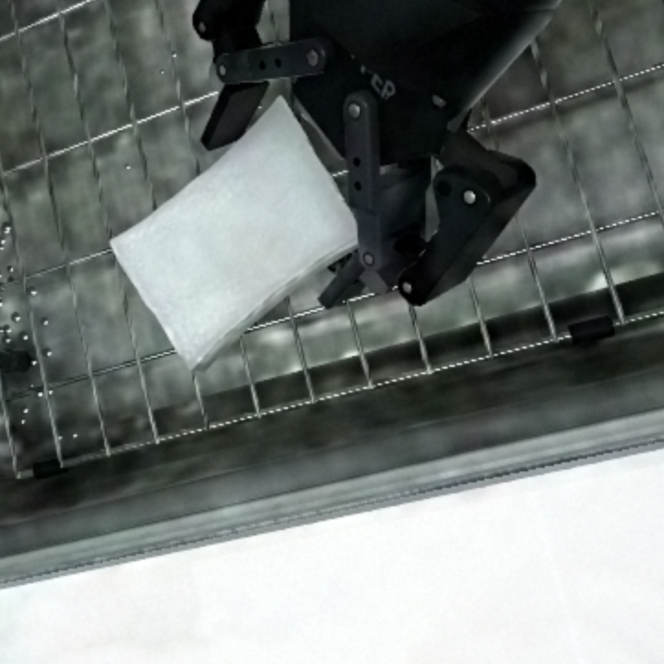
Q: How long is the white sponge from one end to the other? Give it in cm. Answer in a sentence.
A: I'd put the white sponge at 10.3 cm.
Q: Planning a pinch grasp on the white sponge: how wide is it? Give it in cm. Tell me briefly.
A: 7.0 cm wide.
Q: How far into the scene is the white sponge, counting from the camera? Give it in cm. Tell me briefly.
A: 37.2 cm or so.
